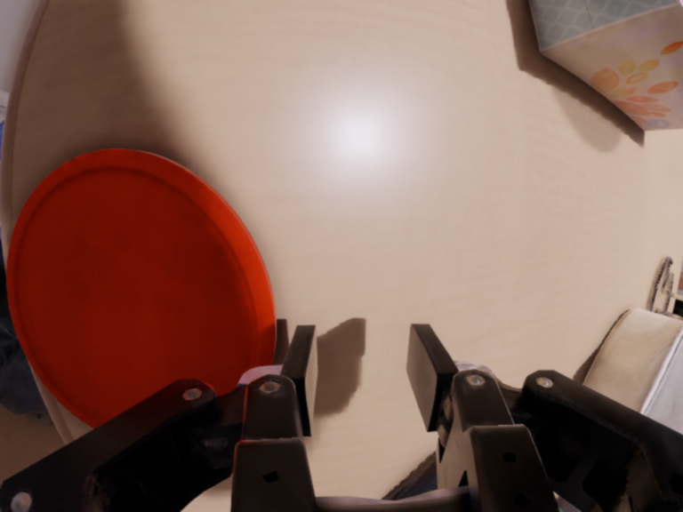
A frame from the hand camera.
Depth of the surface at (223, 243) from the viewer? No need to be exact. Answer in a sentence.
From where the picture was taken, the surface at (223, 243) is about 5 in away.
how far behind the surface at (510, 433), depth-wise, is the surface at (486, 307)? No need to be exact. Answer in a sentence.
The distance from the camera to the surface at (486, 307) exceeds that to the surface at (510, 433) by 5 in.
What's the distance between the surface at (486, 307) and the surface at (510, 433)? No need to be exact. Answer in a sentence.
The distance separating the surface at (486, 307) and the surface at (510, 433) is roughly 5 in.
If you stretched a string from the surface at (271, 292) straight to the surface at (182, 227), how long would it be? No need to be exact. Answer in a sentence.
The actual distance between the surface at (271, 292) and the surface at (182, 227) is close to 2 in.
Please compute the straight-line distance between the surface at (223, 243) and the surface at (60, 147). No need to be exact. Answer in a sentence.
The direct distance between the surface at (223, 243) and the surface at (60, 147) works out to 4 in.
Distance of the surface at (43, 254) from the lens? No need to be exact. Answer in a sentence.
Along the camera's viewing axis, the surface at (43, 254) is 4 in out.
